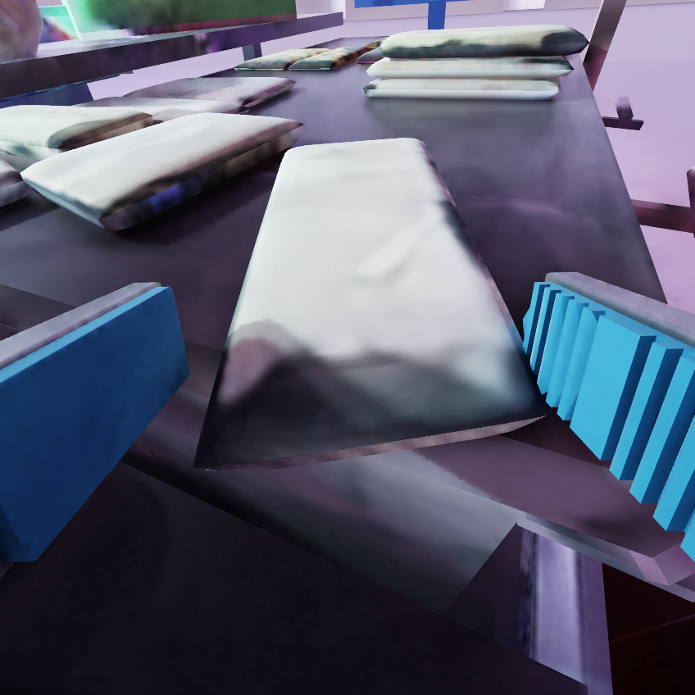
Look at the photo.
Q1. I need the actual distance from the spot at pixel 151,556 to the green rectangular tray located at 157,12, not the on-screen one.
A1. 79.3 centimetres

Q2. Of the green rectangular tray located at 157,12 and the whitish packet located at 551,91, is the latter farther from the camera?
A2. no

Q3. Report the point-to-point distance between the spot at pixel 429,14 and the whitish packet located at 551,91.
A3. 130.8 centimetres

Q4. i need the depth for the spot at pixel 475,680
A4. 16.5 centimetres

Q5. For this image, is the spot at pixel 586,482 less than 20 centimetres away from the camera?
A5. yes

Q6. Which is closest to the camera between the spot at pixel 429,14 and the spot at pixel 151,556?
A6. the spot at pixel 151,556

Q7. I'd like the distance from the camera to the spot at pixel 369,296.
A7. 8.8 centimetres

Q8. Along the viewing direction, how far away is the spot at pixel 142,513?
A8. 21.6 centimetres

